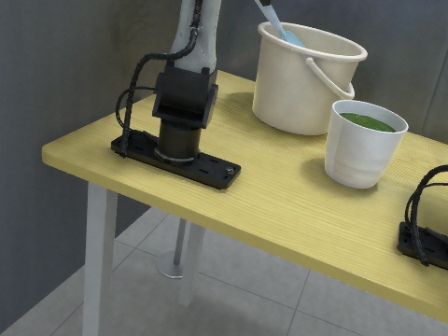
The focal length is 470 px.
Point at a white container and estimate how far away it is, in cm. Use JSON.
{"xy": [352, 131], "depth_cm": 74.3}
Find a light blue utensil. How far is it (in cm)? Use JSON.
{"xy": [287, 38], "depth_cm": 98.4}
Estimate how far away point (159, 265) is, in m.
1.579
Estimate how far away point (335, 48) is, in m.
1.025
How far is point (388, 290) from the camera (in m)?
0.592
